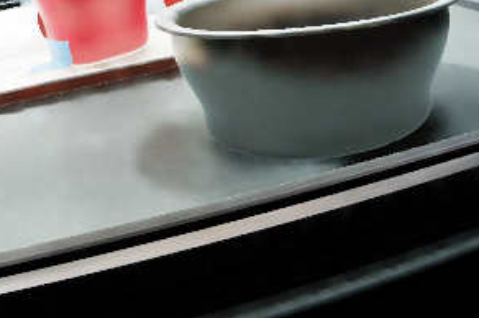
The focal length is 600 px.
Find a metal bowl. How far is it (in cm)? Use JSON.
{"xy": [328, 95], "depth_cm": 19.4}
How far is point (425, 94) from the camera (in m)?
0.224
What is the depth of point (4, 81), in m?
0.354
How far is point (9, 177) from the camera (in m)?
0.222
